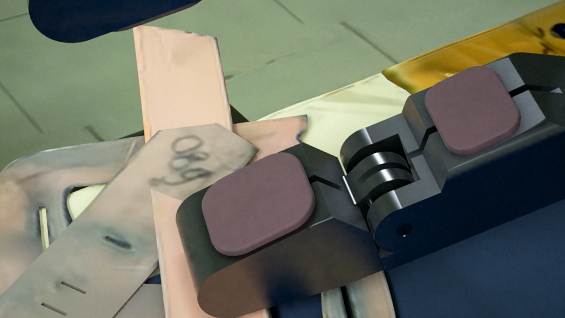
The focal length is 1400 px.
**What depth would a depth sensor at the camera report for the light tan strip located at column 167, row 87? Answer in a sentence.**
It's 48.2 centimeters away.

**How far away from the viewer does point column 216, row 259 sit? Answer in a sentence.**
The depth is 38.7 centimeters.

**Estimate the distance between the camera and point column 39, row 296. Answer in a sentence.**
I'd estimate 40.2 centimeters.

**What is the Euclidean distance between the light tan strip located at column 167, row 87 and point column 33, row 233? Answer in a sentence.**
My estimate is 8.2 centimeters.

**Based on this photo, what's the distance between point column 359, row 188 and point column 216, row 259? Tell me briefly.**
Close to 4.6 centimeters.

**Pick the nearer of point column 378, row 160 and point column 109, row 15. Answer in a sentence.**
Point column 109, row 15 is nearer the lens.

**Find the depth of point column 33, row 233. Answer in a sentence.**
I'd estimate 42.5 centimeters.

